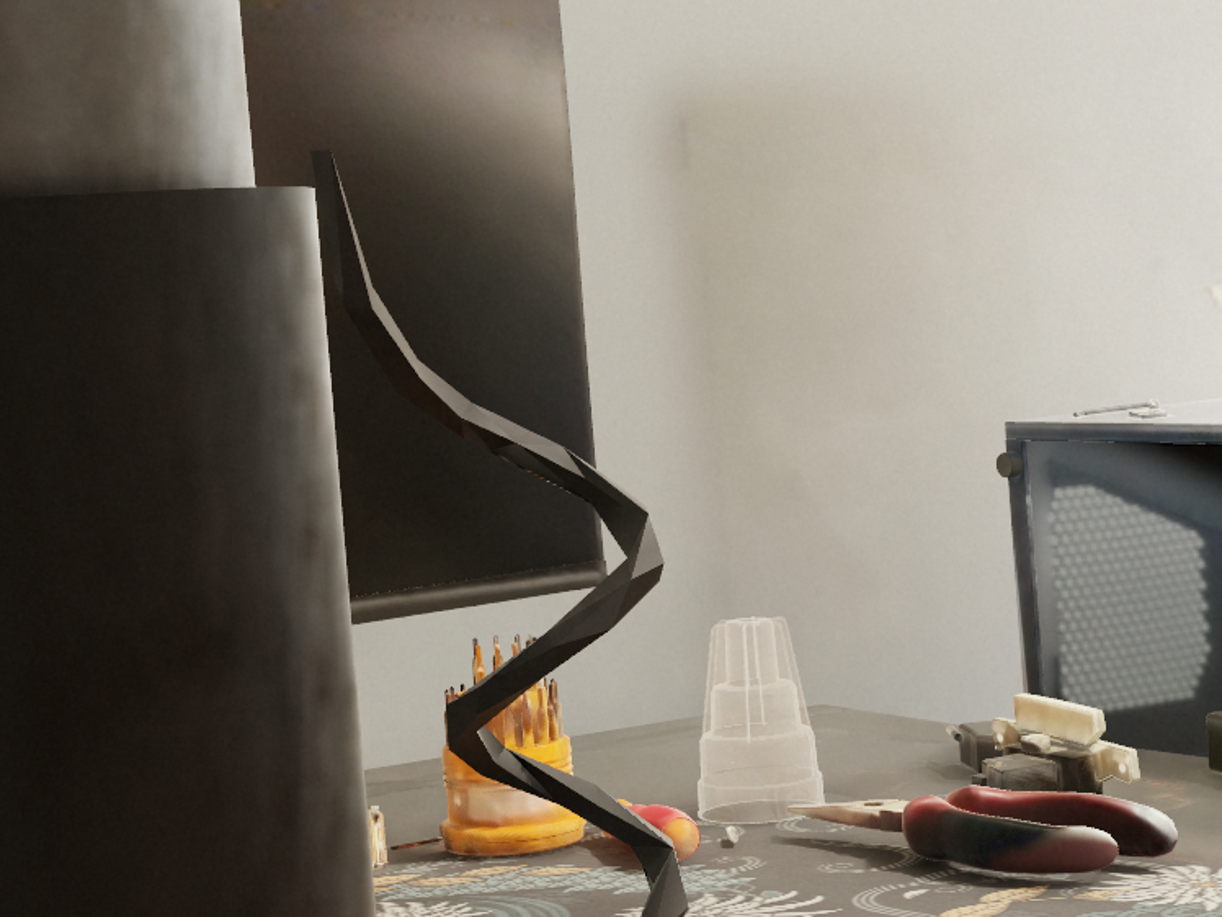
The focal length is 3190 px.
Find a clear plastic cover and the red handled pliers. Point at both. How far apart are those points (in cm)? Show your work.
Clear plastic cover: at (758, 762), depth ≈ 124.2 cm
Red handled pliers: at (985, 813), depth ≈ 114.9 cm
Gap across the image ≈ 8.2 cm
Depth gap = 124.2 - 114.9 = 9.3 cm
Straight-line distance = √(gap across the image² + depth gap²) = √(8.2² + 9.3²) = 12.4 cm
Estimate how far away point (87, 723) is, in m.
0.483
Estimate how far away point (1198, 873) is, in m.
1.096
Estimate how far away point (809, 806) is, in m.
1.204
